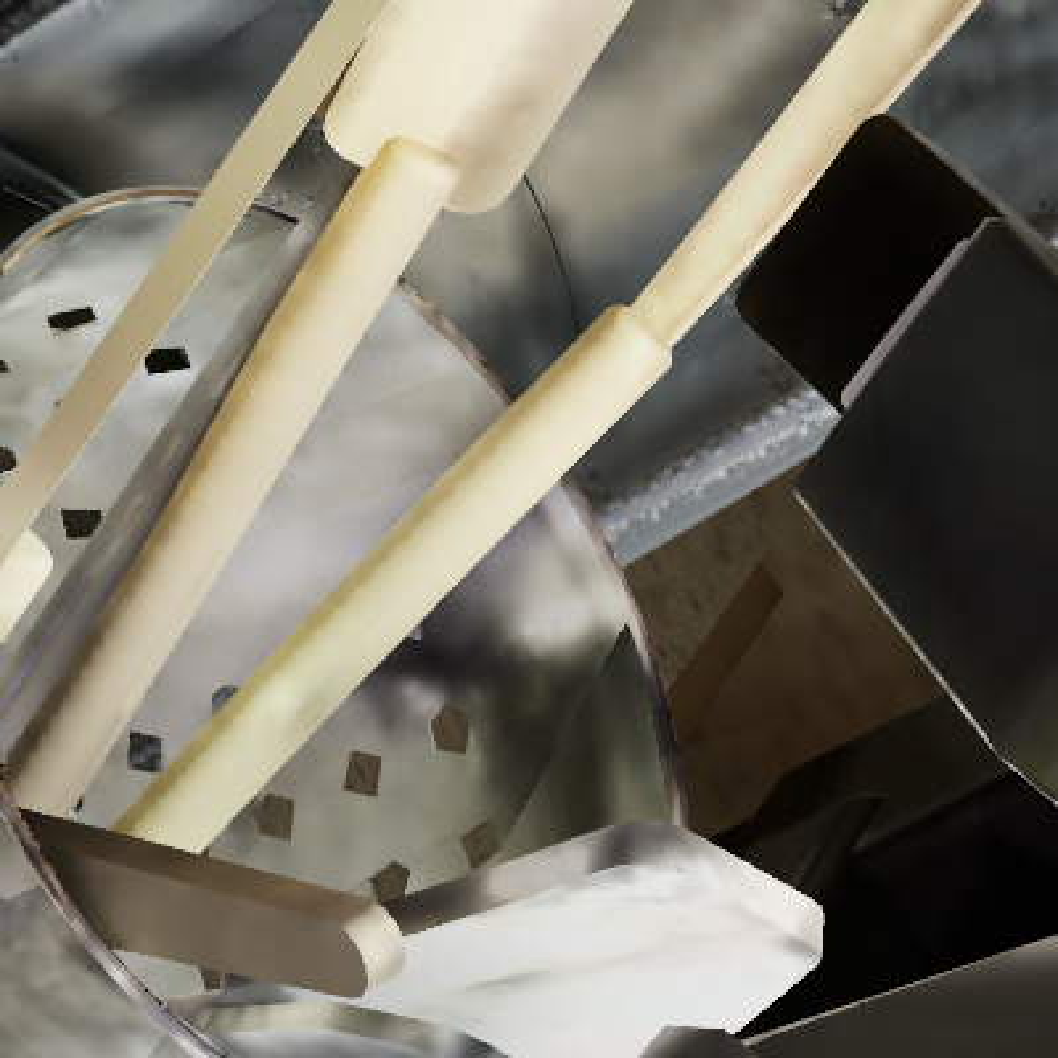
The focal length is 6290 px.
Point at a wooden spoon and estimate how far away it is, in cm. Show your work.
Position in the image: (514, 466)
Endpoints: (522, 394), (584, 452)
Size in pixels = sqrt((584 - 522)**2 + (452 - 394)**2) = 85 px
Real size ~ 1.0 cm
Distance = focal length * real size / size in pixels = 6290 * 1.0 / 85 = 74.0 cm
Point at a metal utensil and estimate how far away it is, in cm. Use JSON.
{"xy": [96, 585], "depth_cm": 73.4}
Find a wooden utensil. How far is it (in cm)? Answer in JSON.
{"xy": [17, 564], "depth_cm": 72.0}
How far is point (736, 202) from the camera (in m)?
0.735
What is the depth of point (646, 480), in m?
0.857
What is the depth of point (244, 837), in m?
0.785
